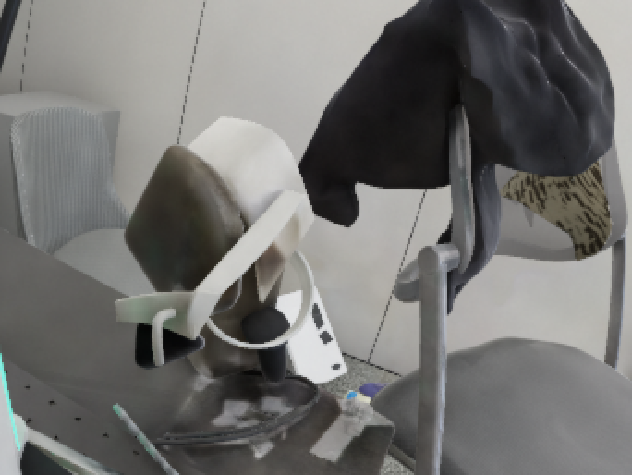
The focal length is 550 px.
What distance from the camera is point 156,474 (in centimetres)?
32.3

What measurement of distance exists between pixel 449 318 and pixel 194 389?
5.236 ft

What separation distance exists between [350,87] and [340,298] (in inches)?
62.37

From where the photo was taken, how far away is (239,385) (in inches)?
17.70

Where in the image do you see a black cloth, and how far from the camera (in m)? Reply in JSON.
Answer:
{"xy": [529, 122], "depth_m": 0.443}

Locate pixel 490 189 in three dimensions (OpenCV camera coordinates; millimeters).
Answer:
(178, -50, 538)

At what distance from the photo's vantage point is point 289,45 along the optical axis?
1.83 metres

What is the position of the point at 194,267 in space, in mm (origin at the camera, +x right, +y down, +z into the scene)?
(-76, 18, 337)

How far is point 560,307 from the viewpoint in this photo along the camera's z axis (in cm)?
175.6

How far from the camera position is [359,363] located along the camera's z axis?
2057 millimetres

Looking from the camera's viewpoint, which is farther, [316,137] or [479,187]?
[316,137]

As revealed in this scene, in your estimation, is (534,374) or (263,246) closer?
(263,246)

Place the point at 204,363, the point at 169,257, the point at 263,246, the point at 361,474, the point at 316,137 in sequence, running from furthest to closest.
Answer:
the point at 316,137 > the point at 204,363 > the point at 361,474 > the point at 169,257 > the point at 263,246

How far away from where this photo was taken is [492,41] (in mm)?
408

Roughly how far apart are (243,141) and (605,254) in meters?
1.65

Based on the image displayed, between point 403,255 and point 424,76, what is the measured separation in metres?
1.48

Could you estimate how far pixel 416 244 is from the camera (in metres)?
1.88

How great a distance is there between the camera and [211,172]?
33.0cm

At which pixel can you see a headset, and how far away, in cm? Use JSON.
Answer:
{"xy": [231, 268], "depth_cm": 29.7}
